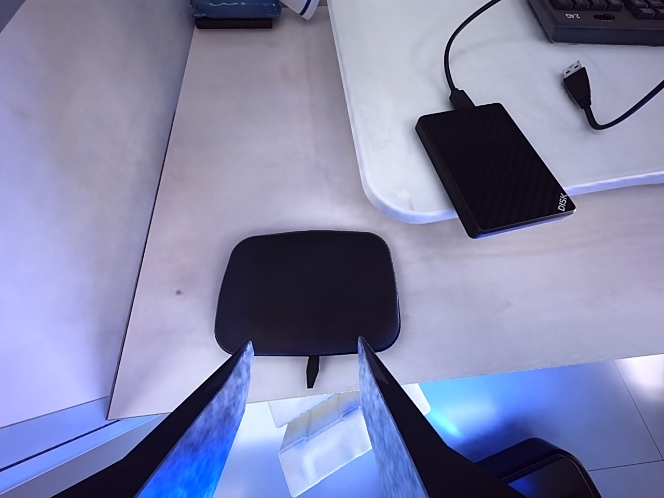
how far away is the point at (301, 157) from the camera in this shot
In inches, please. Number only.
10.3
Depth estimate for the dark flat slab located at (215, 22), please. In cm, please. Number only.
34.6
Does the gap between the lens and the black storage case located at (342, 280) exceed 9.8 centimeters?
yes
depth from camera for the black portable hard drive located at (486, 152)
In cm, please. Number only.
17.3
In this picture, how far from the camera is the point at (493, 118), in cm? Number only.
18.6
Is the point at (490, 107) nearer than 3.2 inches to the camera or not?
no
